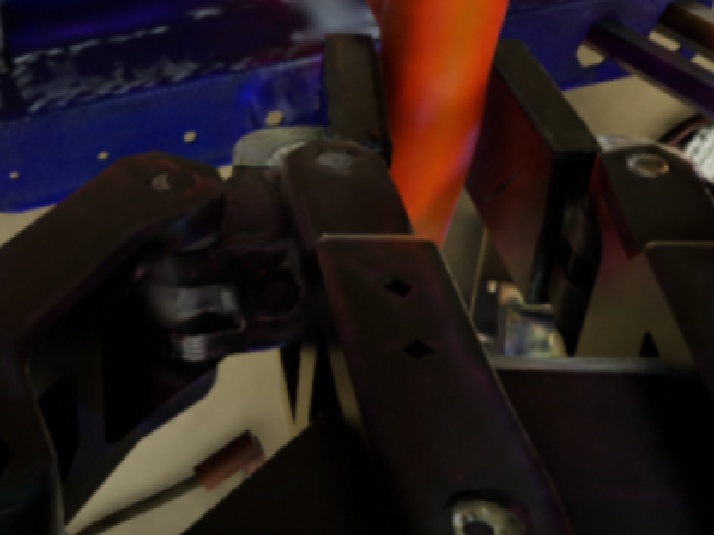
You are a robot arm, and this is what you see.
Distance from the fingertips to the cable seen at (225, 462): 28.8 cm.
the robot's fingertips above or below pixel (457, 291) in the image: Above.
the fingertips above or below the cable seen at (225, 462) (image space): Above.
